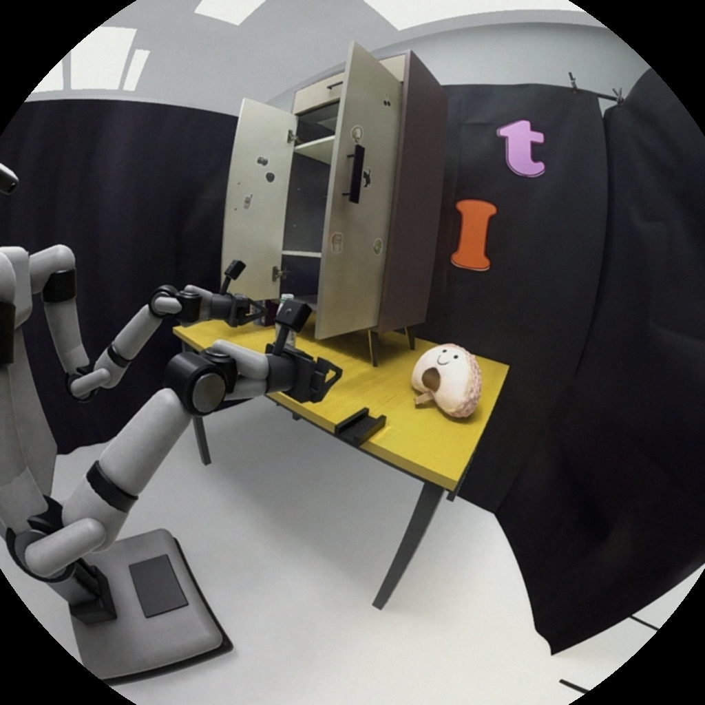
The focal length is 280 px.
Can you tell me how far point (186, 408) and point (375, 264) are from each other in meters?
0.61

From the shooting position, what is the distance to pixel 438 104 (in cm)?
71.2

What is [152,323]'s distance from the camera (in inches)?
18.84

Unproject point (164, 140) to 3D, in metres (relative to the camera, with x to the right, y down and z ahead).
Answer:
(-1.041, -1.179, 1.022)

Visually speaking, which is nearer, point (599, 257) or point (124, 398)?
point (599, 257)

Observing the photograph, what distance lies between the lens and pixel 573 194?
726 mm

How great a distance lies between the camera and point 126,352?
1.513ft

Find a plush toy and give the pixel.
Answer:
(452,370)

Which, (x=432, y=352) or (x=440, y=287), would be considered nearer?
(x=432, y=352)

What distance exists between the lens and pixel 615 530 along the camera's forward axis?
0.46m

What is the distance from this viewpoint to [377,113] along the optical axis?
1.805ft

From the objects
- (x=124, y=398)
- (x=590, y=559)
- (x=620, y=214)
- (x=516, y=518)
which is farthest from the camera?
(x=124, y=398)

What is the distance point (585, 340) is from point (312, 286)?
1.18 meters

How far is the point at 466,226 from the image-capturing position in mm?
1017

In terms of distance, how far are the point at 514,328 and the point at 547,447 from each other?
50.0 centimetres

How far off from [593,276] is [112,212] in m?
2.15

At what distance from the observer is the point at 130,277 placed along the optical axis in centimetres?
115.9

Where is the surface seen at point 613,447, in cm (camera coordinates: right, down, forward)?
(81.9, 29.7, 59.3)
